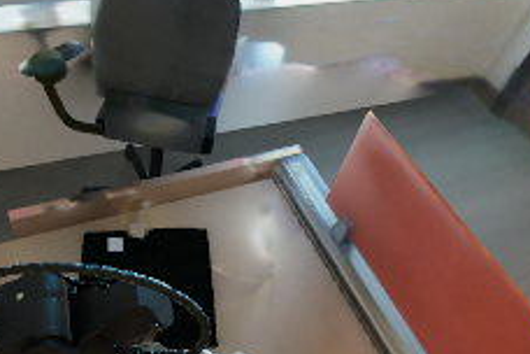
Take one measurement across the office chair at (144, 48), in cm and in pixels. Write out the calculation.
True span: about 48.8 cm
Endpoints: (90, 7), (220, 107)
Span in pixels = sqrt((220 - 90)^2 + (107 - 7)^2) = 164 px
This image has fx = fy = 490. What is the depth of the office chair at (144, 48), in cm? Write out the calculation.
Depth = focal length * true span / span in pixels = 490 * 48.8 / 164 = 145.8 cm
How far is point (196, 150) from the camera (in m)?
1.73
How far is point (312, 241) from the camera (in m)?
1.31
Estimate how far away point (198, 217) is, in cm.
128.7
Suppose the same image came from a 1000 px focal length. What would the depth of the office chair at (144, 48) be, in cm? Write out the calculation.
Depth = focal length * true span / span in pixels = 1000 * 48.8 / 164 = 297.6 cm
